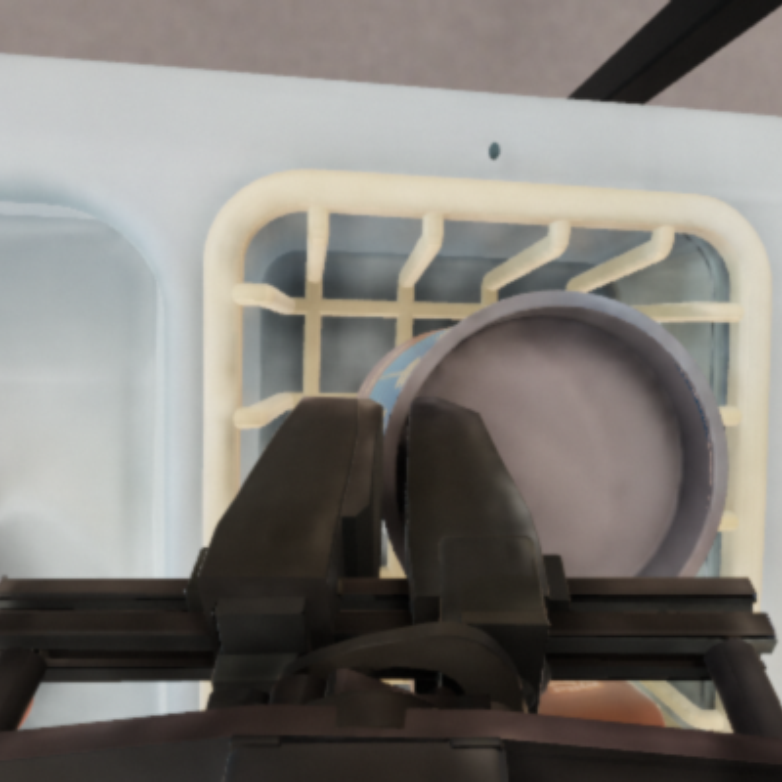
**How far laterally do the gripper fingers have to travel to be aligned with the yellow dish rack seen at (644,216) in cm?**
Right by 5.5 cm.

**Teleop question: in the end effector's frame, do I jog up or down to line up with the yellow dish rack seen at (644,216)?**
Up.

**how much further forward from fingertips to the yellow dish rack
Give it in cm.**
6.0 cm.

